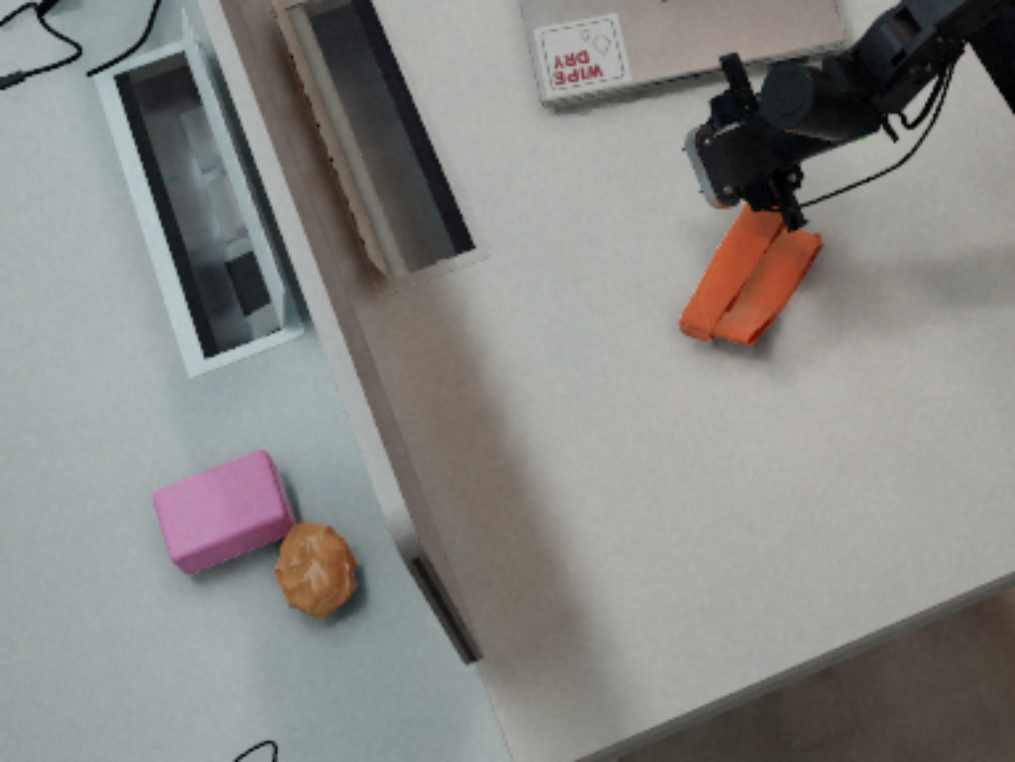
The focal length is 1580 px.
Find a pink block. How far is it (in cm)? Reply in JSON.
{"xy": [228, 509], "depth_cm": 142.3}
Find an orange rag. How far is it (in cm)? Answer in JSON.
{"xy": [736, 284], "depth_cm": 151.5}
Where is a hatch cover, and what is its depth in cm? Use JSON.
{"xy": [360, 181], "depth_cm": 162.4}
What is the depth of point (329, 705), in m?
1.386
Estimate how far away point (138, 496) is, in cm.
148.1
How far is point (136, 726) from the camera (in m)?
1.386
